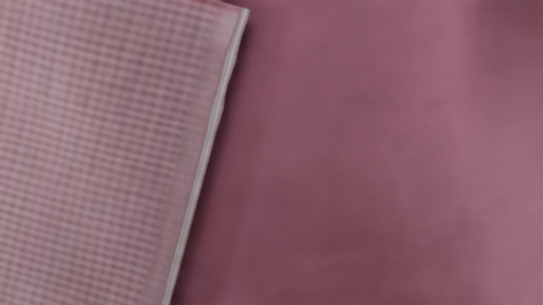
Looking at this photo, what's the depth of the point at (160, 48)? 0.19 meters.
I want to know how far the point at (156, 255) is from the camera. 0.20 meters.
What's the camera depth reading for the point at (179, 104)? 0.20 meters.
Could you estimate how far the point at (375, 25) is from the camera? 0.20 meters.
What is the true 3D distance from the point at (304, 60) to the point at (99, 205)? 0.08 meters.
From the camera, how far is the point at (99, 205)? 0.20 meters.
Check: the point at (340, 287) nearer than 0.5 meters to camera? Yes.
What distance separates the point at (304, 60) from the camera? 0.20 meters.
